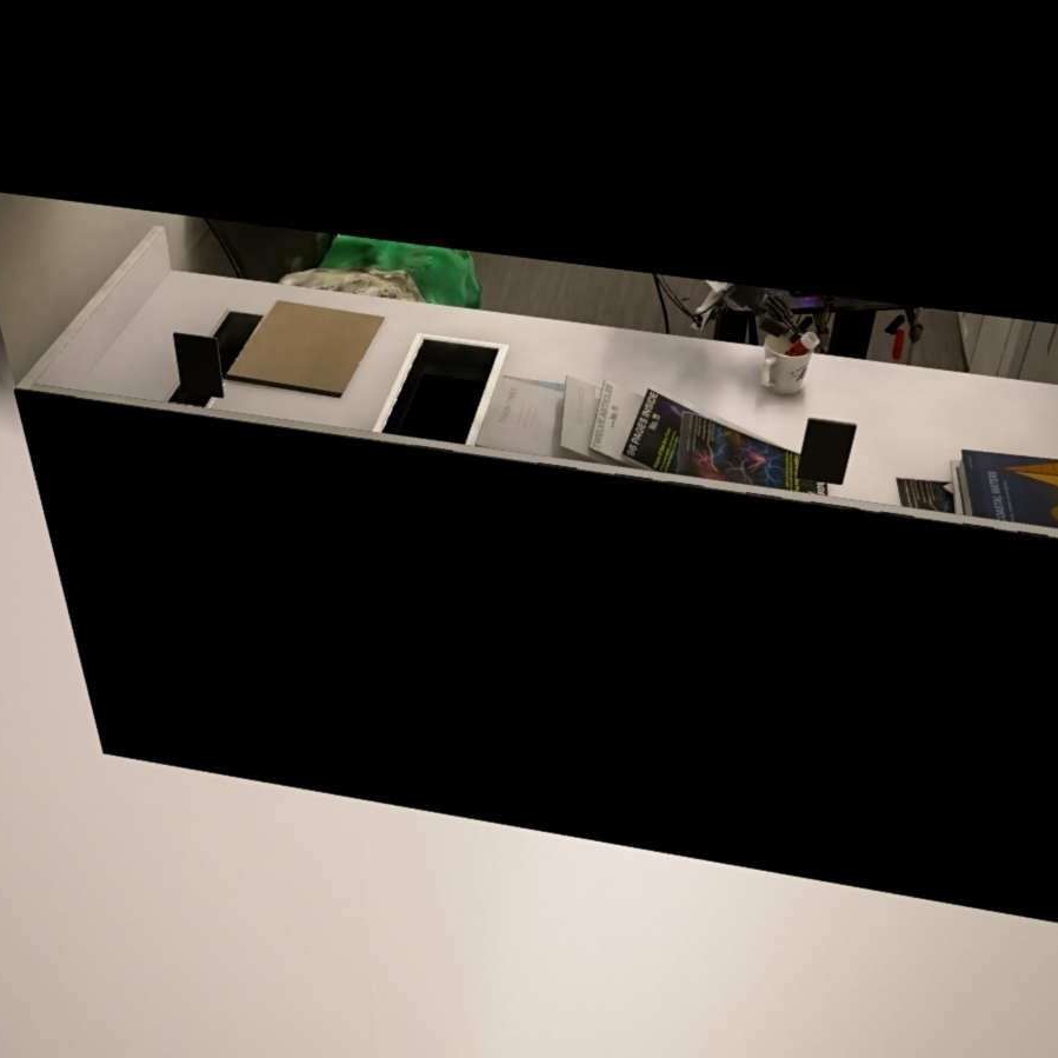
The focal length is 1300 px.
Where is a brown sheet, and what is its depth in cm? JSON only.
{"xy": [279, 356], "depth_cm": 250.2}
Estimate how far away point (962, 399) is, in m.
2.48
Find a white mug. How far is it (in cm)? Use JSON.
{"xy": [772, 366], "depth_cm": 244.3}
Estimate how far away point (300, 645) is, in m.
2.48
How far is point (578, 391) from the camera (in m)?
2.28
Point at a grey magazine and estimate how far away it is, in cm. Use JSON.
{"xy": [573, 421], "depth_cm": 220.5}
